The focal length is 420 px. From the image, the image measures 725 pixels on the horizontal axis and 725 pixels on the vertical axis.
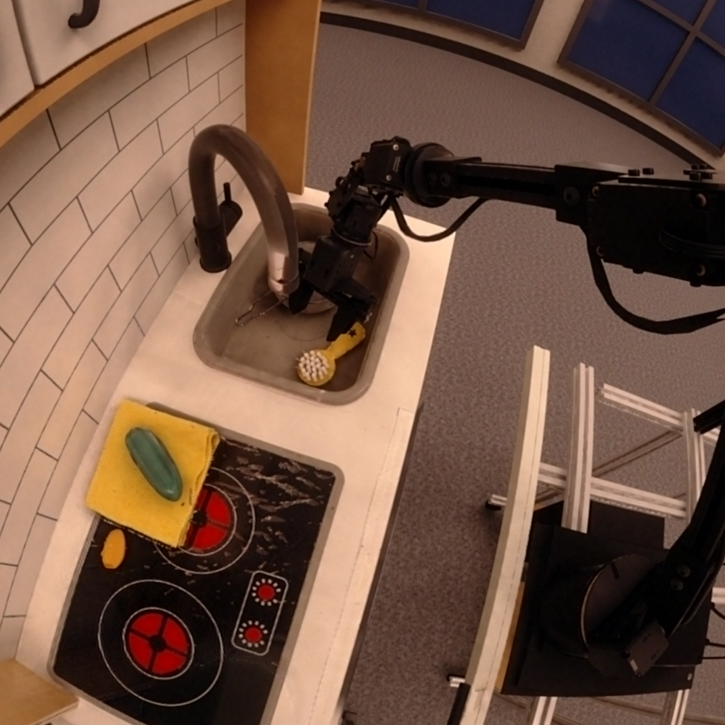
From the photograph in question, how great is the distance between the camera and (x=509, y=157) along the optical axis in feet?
5.889

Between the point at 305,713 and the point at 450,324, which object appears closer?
the point at 305,713

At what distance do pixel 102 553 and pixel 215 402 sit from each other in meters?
0.170

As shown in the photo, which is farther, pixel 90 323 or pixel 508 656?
pixel 508 656

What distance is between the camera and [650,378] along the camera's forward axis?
128.0 centimetres

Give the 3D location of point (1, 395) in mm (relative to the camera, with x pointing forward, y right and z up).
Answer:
(207, -237, -20)

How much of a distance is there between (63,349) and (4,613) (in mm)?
226

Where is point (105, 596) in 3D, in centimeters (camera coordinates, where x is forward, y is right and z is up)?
(26.7, -21.3, -18.9)

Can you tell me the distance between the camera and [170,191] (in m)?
0.344

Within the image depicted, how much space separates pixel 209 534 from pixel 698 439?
57.5 centimetres

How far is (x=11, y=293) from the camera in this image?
19.7cm

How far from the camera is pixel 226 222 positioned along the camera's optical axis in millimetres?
411

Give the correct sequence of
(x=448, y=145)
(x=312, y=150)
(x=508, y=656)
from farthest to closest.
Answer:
(x=448, y=145)
(x=312, y=150)
(x=508, y=656)

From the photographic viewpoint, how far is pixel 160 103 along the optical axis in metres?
0.272

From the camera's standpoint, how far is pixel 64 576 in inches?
10.61

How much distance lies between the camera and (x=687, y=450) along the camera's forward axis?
16.80 inches

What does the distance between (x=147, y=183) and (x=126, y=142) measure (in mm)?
52
